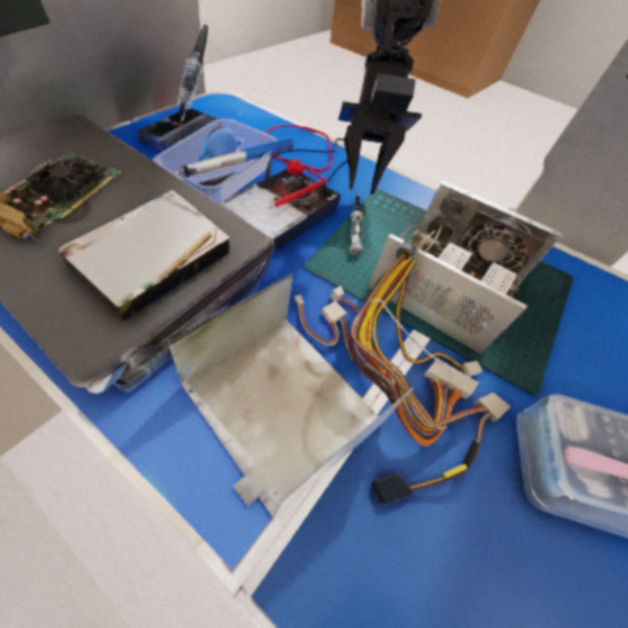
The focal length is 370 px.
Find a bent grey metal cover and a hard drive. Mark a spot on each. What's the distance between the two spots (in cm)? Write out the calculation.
Bent grey metal cover: at (283, 449), depth ≈ 33.0 cm
Hard drive: at (165, 229), depth ≈ 38.6 cm
Offset in the image plane ≈ 24.3 cm
Depth offset = 38.6 − 33.0 = 5.6 cm
Total distance = √(offset in the image plane² + depth offset²) = √(24.3² + 5.6²) = 24.9 cm
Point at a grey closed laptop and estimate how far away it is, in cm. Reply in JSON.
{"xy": [79, 342], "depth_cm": 32.7}
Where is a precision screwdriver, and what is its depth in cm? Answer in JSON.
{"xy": [356, 232], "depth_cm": 49.5}
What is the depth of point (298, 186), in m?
0.515
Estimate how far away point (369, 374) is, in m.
0.340
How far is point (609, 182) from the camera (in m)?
0.516
